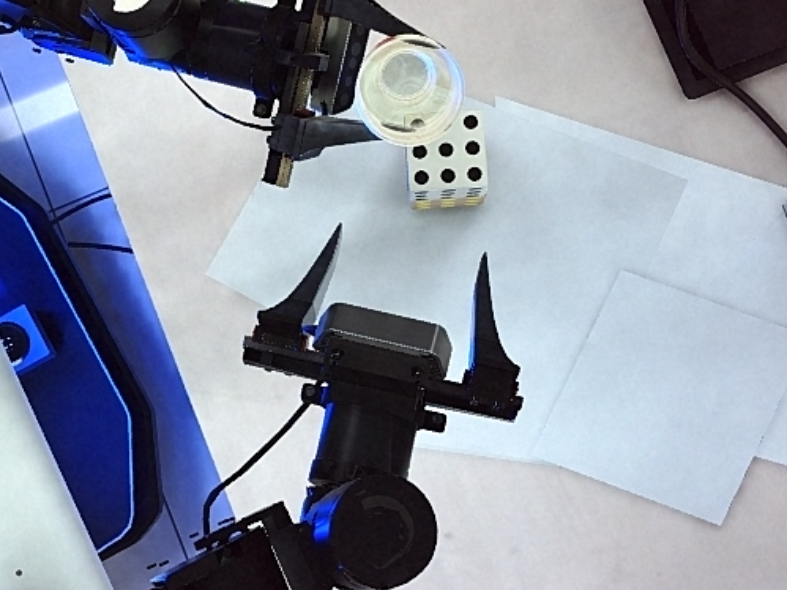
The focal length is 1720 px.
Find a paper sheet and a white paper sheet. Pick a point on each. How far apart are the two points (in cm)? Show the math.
Paper sheet: pixel (656, 420), depth ~ 132.1 cm
White paper sheet: pixel (745, 261), depth ~ 132.8 cm
Offset across the image ~ 14.1 cm
Depth offset = 132.8 - 132.1 = 0.7 cm
Straight-line distance = sqrt(offset across the image**2 + depth offset**2) = sqrt(14.1**2 + 0.7**2) = 14.1 cm
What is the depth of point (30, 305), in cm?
201.3
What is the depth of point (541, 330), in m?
1.341
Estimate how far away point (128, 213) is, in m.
1.392
